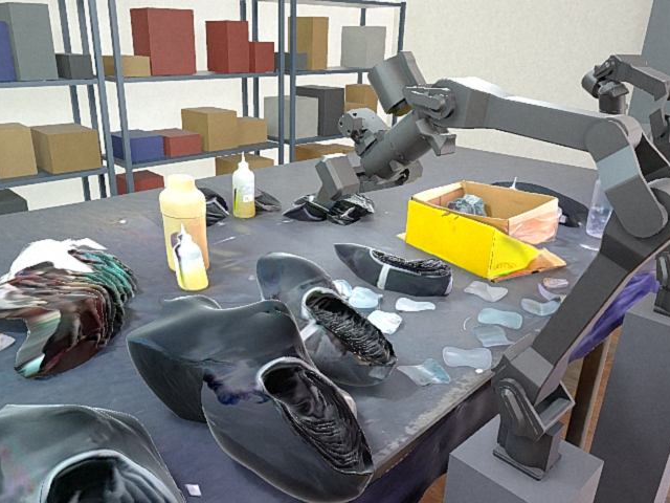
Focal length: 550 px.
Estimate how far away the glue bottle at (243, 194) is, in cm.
162.3
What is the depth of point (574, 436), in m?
1.65
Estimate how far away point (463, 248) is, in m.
1.24
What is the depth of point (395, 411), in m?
0.79
